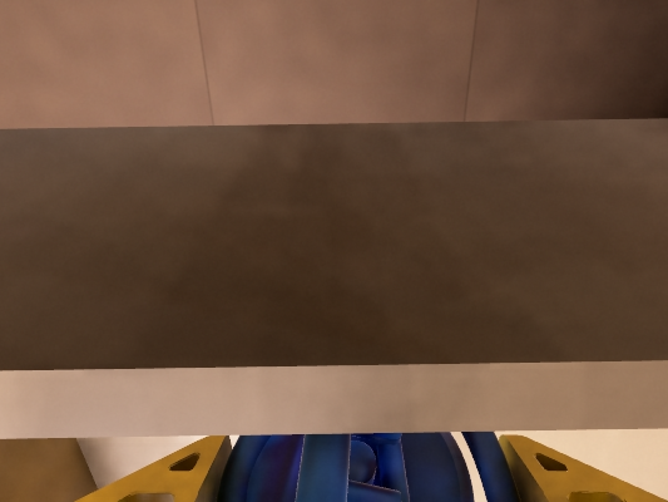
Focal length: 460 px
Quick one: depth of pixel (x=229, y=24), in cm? 66.0
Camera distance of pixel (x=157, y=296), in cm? 5.8
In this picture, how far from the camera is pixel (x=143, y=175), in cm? 9.9
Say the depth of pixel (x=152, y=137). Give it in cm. 12.7
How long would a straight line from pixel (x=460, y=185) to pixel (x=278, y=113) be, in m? 0.670
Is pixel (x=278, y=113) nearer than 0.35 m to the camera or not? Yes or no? no
